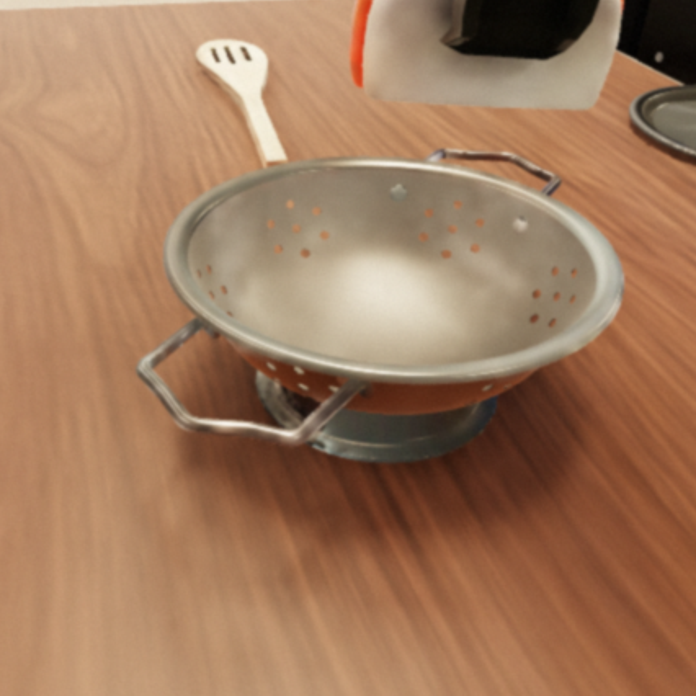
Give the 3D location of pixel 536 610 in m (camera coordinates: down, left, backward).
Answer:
(0.047, -0.034, -0.162)

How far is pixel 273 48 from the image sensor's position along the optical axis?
0.432 meters

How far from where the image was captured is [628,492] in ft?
0.619

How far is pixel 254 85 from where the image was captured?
0.368 meters

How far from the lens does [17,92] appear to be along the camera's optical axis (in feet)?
1.191

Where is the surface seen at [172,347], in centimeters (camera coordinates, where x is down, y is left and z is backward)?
(0.0, 3.3, -16.1)

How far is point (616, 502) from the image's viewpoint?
0.186 metres

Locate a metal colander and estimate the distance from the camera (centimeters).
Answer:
(414, 335), 21.6 centimeters

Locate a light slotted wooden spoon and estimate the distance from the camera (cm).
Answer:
[236,77], 37.6 cm

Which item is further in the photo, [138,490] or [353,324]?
[353,324]

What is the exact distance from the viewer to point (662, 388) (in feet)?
0.722

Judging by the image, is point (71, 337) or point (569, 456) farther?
point (71, 337)

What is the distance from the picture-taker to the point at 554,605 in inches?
6.41

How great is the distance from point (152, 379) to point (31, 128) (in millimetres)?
220

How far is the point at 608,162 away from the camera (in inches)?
13.21

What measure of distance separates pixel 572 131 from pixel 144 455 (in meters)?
0.245

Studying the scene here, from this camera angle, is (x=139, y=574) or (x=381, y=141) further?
(x=381, y=141)

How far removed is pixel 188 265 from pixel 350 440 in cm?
5.2

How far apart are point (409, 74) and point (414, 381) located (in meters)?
0.070
